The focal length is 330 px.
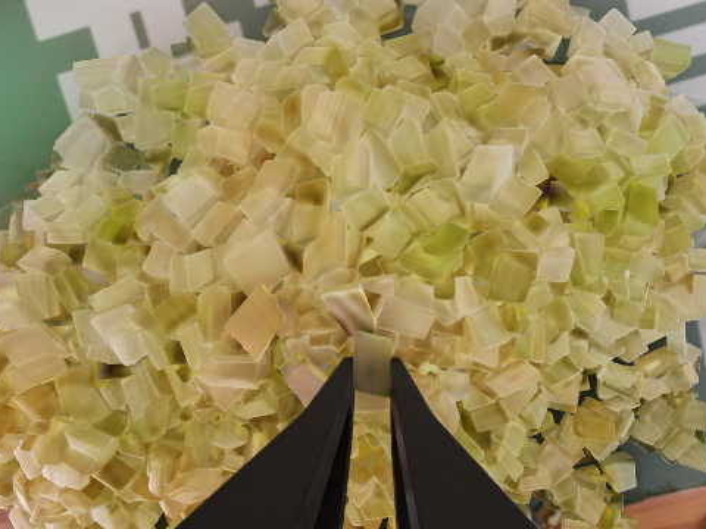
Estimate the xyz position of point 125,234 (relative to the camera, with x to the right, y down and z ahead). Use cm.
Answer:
(-9.9, -1.3, 14.9)

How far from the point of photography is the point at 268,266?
0.398 feet

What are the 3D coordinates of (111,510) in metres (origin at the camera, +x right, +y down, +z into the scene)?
(-0.120, 0.123, 0.170)

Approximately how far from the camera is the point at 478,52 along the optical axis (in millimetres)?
149

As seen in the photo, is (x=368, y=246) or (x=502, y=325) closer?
(x=502, y=325)

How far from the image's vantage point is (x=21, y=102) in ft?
0.581

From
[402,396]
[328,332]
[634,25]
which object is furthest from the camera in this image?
[634,25]

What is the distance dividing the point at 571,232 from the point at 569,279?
0.059 feet

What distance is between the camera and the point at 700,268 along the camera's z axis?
0.489 ft

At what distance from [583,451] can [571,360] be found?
0.226ft

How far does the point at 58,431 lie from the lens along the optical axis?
14.2 centimetres

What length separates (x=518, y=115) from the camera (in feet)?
0.392

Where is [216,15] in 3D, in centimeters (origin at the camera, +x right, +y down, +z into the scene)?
(-6.4, -11.9, 16.0)

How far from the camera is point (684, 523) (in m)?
0.169

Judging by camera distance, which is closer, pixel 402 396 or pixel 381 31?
pixel 402 396

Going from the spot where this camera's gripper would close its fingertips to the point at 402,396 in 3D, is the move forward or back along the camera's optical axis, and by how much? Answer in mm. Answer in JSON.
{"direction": "back", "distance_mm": 30}

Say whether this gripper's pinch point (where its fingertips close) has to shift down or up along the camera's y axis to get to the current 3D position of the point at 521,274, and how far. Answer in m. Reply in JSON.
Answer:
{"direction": "up", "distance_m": 0.032}

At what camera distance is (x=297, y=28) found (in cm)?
15.1

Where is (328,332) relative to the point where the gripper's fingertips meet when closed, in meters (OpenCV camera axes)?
(-0.016, -0.008, 0.022)

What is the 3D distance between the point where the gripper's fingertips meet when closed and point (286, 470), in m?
0.056

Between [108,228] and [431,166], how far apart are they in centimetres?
13.9

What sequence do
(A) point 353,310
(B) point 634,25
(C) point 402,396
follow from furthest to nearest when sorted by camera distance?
(B) point 634,25 > (A) point 353,310 > (C) point 402,396

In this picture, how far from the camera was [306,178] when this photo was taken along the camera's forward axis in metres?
0.132

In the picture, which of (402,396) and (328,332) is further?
(328,332)

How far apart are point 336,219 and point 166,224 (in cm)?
7.5

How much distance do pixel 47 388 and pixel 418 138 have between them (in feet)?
0.570

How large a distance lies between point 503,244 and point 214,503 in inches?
4.18
